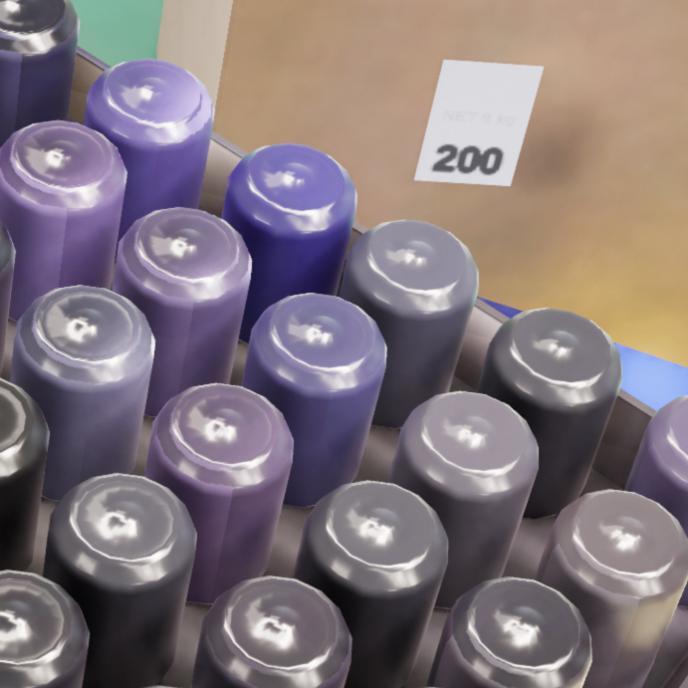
**I need to know if point 406,265 is closer than 2 meters to the camera. (yes/no)**
yes

**I need to know if point 130,555 is closer than 0.6 meters to the camera. (yes/no)**
no

**I need to know if point 297,525 is closer than 0.9 meters to the camera. (yes/no)**
no

**I need to know if point 222,580 is closer than 0.6 meters to the camera. (yes/no)**
no

